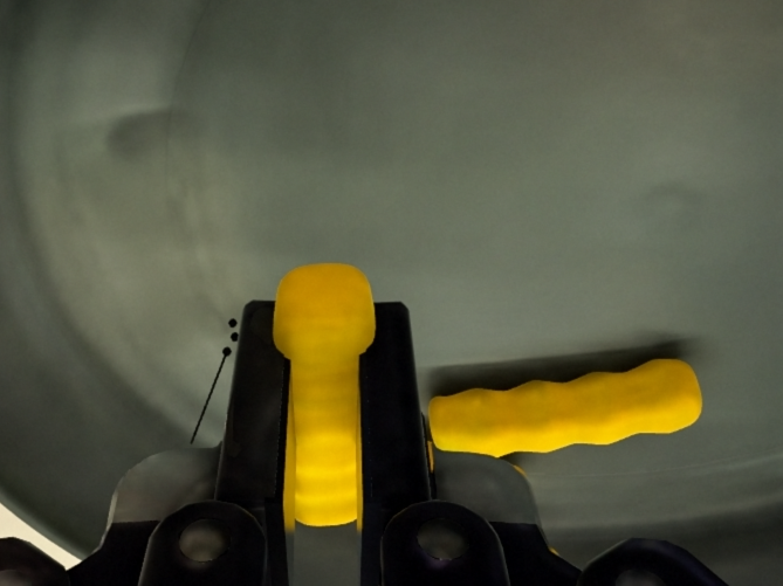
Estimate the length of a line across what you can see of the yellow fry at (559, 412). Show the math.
Physical size ≈ 5.2 cm
Edge pixels: (431, 433), (699, 390)
Apparent size = √((699 − 431)² + (433 − 390)²) = 271 px
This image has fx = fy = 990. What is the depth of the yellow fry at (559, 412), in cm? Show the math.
Depth = focal length × physical size ÷ apparent size = 990 × 5.2 ÷ 271 = 19.0 cm
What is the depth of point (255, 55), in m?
0.15
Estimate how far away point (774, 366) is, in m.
0.20
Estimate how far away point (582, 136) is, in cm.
15.8
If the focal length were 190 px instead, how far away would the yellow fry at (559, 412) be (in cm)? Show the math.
Depth = focal length × physical size ÷ apparent size = 190 × 5.2 ÷ 271 = 3.6 cm
